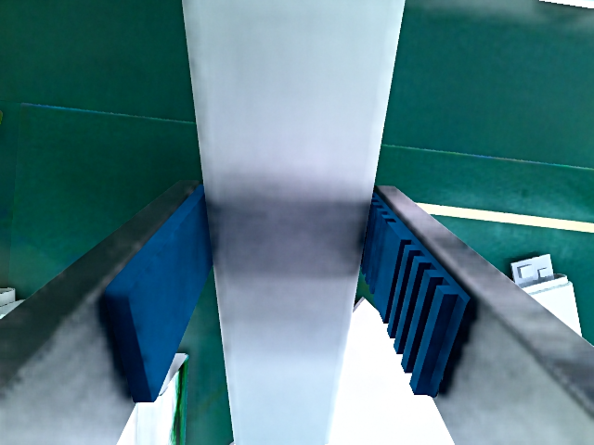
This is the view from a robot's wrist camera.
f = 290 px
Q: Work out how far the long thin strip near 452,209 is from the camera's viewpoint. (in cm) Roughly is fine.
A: 19 cm.
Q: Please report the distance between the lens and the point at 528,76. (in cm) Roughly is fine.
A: 19 cm.
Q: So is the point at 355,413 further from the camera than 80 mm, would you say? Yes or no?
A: Yes.
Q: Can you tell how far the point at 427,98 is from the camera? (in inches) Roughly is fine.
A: 7 in.
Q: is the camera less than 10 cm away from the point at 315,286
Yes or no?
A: Yes.
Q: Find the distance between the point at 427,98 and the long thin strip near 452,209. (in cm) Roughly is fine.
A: 7 cm.
